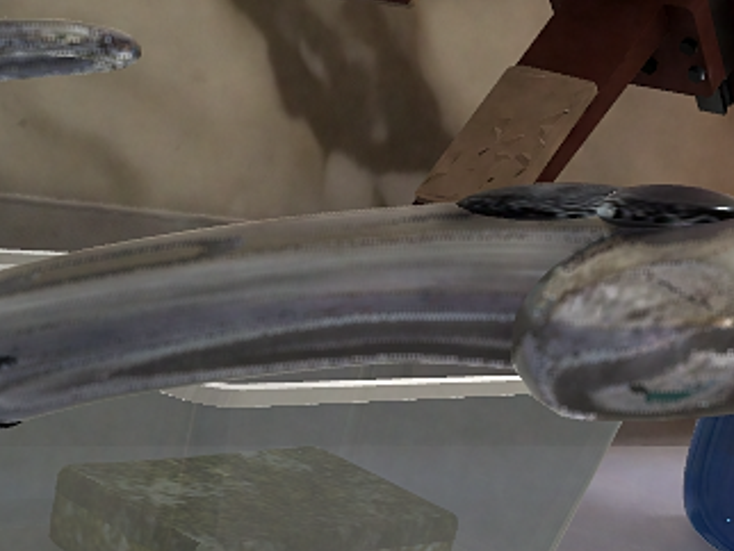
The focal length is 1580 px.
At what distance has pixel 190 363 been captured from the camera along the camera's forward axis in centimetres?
27.5

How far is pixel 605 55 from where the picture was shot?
337mm

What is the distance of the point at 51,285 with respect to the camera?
0.285m

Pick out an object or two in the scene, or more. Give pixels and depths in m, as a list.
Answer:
- silver faucet spout [605, 329]: 0.227 m

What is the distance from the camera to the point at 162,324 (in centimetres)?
27.3

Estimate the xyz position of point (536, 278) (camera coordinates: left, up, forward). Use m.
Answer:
(-0.026, -0.001, 0.242)

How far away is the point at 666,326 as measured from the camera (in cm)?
22.3

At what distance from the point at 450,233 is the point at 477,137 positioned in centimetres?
8.2

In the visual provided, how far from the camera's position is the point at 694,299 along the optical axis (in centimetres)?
22.3

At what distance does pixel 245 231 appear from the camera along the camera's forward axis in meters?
0.274

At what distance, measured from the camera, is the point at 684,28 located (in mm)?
343

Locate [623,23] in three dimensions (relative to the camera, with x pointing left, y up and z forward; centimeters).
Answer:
(-5.5, 5.3, 34.1)
